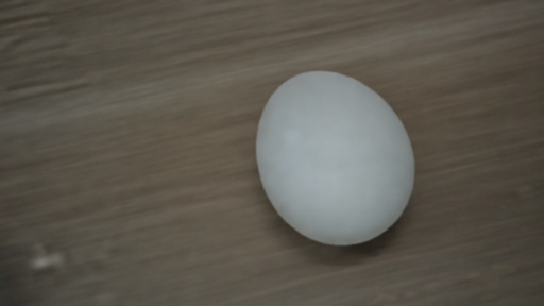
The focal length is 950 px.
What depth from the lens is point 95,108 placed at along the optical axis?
1.038 feet

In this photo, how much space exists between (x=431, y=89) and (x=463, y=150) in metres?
0.024

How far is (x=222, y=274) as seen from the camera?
0.287m

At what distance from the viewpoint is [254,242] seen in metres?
0.292

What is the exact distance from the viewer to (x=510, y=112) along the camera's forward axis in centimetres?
30.9

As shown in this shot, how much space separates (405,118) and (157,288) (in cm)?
9.6

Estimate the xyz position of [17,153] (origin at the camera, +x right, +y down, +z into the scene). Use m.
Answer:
(-0.083, 0.000, 0.310)

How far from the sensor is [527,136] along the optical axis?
1.000 feet

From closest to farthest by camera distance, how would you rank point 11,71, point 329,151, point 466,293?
point 329,151 → point 466,293 → point 11,71

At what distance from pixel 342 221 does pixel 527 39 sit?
10.8cm

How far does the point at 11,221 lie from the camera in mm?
299

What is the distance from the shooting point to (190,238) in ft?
0.962

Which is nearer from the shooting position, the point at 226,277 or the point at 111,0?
the point at 226,277

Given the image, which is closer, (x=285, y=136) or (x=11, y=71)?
(x=285, y=136)

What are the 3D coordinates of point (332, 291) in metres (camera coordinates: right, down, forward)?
(0.018, 0.041, 0.284)

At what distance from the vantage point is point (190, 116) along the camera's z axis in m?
0.314

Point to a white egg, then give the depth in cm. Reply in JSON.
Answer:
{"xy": [357, 141], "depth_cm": 25.6}

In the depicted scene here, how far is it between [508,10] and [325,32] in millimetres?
64
